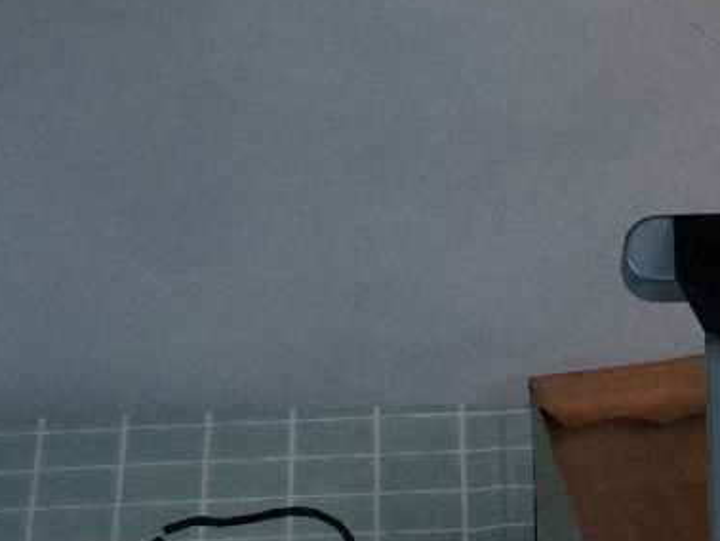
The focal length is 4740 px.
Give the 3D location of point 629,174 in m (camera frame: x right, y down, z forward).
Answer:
(0.147, -0.052, 2.582)

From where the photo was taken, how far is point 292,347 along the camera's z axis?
8.670 feet

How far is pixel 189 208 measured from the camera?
8.528ft

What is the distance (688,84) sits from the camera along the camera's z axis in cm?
255.3

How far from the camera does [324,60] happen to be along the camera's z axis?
2.551 m

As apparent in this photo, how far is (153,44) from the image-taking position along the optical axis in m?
2.549

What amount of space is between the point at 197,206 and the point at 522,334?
0.645 ft

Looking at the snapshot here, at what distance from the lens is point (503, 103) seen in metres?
2.562

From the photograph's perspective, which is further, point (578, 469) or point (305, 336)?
point (305, 336)

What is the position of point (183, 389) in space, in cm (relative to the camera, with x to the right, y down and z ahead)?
(-9.9, 6.7, 265.8)

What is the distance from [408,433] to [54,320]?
8.17 inches

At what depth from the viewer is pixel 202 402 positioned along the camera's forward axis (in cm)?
266.2

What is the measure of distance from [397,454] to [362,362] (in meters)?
0.069

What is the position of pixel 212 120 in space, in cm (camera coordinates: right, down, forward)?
(-8.0, -8.1, 257.1)

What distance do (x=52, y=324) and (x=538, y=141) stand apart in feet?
0.964

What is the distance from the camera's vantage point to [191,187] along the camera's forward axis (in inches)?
102.07

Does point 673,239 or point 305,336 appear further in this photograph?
point 305,336

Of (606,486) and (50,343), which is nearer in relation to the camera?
(606,486)

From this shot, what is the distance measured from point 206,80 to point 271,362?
18.1 centimetres

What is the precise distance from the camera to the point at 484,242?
2.606 metres

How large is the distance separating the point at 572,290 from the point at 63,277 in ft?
0.924

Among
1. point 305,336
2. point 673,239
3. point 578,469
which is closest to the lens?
point 673,239

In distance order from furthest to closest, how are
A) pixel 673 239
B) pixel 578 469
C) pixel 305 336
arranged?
pixel 305 336
pixel 578 469
pixel 673 239
